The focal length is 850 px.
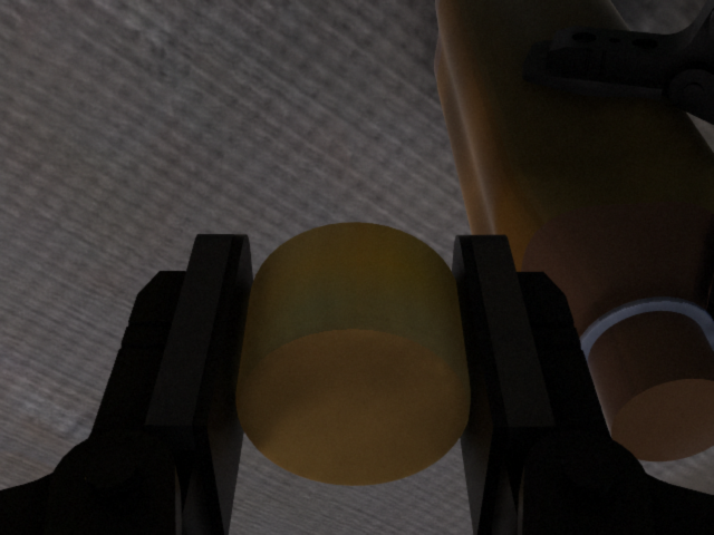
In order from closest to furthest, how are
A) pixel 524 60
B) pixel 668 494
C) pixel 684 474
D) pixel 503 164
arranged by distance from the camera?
1. pixel 668 494
2. pixel 503 164
3. pixel 524 60
4. pixel 684 474

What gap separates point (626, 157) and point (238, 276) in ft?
0.417

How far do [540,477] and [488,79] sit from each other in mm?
177

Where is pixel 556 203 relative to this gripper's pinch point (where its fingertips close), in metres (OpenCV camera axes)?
(0.047, -0.021, 0.079)

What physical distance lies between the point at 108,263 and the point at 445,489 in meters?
0.256

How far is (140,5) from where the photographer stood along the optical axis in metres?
0.329

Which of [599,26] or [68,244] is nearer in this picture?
[599,26]

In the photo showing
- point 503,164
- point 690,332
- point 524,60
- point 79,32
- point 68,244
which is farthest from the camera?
point 68,244

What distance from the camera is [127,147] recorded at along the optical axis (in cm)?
36.9

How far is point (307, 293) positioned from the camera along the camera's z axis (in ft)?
0.341

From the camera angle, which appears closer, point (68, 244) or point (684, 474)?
point (68, 244)

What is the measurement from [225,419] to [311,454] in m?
0.014

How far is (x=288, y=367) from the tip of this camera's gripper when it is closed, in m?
0.021

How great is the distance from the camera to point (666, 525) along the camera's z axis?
0.278ft

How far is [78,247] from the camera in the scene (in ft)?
1.326

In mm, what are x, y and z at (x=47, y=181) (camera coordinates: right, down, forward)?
(-138, -39, 380)

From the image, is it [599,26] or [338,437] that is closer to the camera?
[338,437]

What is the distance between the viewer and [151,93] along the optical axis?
1.158 ft

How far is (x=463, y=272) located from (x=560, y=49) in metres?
0.137

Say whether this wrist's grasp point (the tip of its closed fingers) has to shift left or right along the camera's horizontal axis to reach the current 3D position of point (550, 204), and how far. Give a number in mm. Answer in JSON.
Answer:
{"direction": "right", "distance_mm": 46}

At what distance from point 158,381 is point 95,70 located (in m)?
0.281

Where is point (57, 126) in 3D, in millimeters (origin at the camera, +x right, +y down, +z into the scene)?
(-127, -60, 362)

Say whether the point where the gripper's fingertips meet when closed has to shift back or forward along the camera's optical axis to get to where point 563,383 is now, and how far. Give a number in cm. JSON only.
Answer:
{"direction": "back", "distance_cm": 2.0}

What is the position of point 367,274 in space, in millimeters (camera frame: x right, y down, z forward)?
(1, 1, 105)

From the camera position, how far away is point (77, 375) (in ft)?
1.502

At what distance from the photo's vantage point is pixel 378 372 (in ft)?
0.333

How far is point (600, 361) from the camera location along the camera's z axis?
18.6 centimetres
